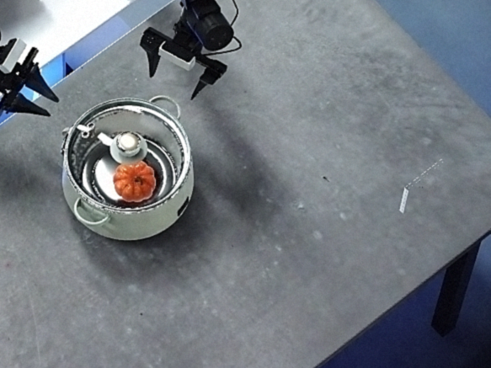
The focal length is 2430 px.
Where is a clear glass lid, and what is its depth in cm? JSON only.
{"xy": [147, 153], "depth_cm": 449.9}
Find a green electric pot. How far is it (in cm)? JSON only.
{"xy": [118, 223], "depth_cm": 450.8}
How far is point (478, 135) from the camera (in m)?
4.709
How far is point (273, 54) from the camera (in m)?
4.784
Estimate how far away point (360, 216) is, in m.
4.626
